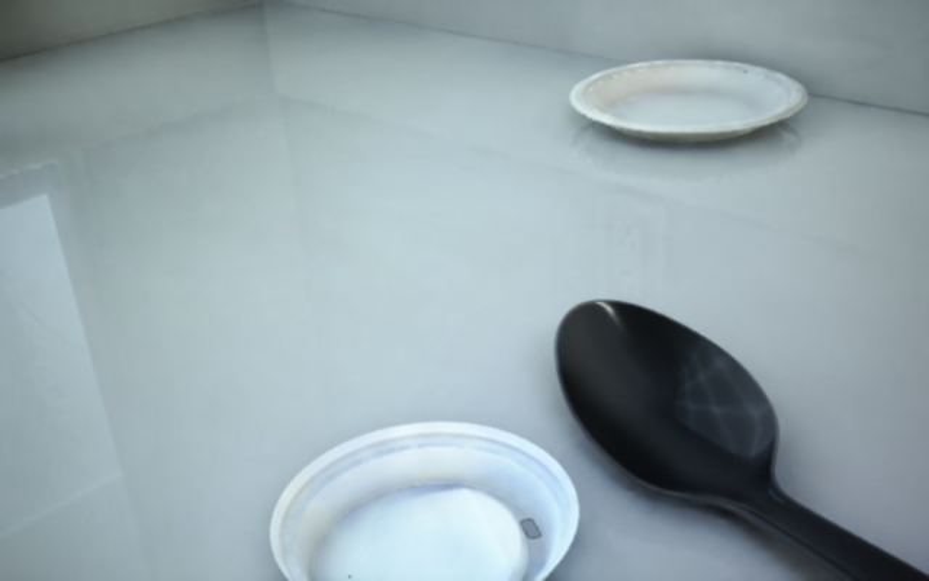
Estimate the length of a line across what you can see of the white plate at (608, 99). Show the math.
True size ≈ 14.7 cm
Edges: (570, 100), (806, 100)
Size in pixels = 806 - 570 = 236 px
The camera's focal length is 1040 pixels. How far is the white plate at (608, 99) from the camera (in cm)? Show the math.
Distance = focal length * true size / size in pixels = 1040 * 14.7 / 236 = 64.8 cm
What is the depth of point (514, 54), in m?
0.86
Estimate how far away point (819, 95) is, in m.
0.71
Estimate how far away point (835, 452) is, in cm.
36.2
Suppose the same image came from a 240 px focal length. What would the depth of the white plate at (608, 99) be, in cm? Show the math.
Distance = focal length * true size / size in pixels = 240 * 14.7 / 236 = 14.9 cm
